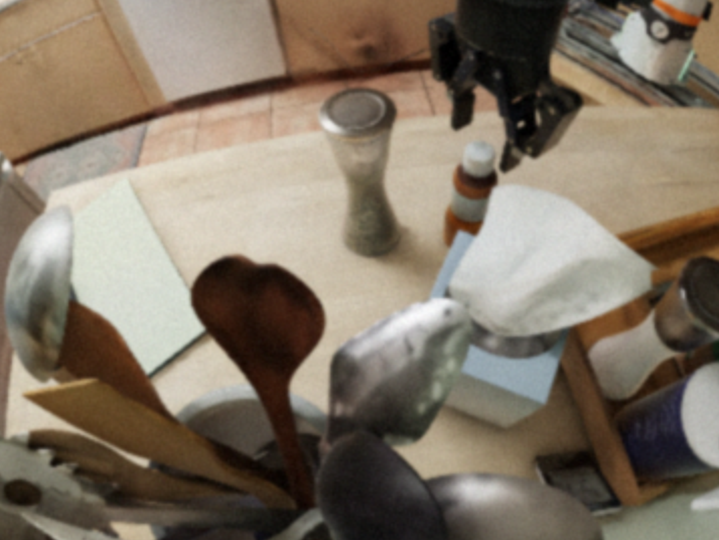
1. closest to cam between the steel ladle located at (35, 273) and the spot at (528, 69)?
the steel ladle located at (35, 273)
2. i need the depth for the dark wooden spoon located at (254, 331)
I need it in m.
around 0.224 m
3. Give an estimate of the distance between the dark wooden spoon located at (254, 331) and the spot at (47, 260). I need it in m.
around 0.110 m
4. Which is nearest the camera out of the wooden turner located at (188, 454) and the black spoon located at (359, 508)?
the black spoon
